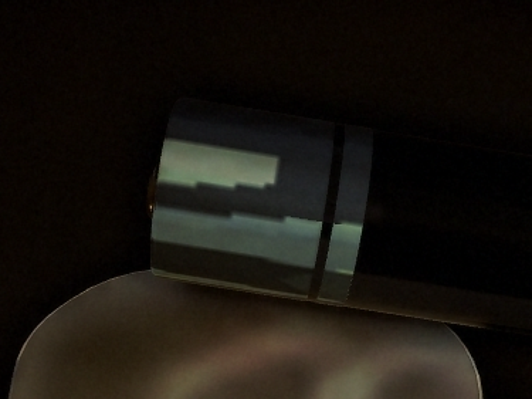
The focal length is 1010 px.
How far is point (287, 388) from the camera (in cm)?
8.1
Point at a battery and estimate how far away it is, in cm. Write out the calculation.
Position in the image: (270, 222)
Endpoints: (442, 322), (470, 145)
Size in pixels = sqrt((470 - 442)^2 + (322 - 145)^2) = 179 px
Actual size: about 1.4 cm
Depth = focal length * actual size / size in pixels = 1010 * 1.4 / 179 = 7.9 cm
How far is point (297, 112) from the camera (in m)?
0.085
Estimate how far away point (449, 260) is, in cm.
7.4
